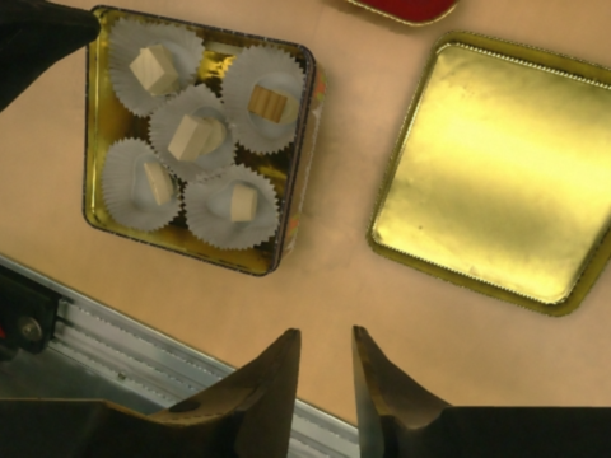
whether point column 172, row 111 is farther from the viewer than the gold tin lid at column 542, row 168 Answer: Yes.
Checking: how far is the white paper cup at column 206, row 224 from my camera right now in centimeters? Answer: About 30.9 centimeters.
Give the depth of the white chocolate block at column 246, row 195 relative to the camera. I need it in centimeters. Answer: About 28.9 centimeters.
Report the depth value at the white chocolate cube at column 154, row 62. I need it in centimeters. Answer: About 27.3 centimeters.
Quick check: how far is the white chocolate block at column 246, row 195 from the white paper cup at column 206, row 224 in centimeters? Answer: About 4.9 centimeters.
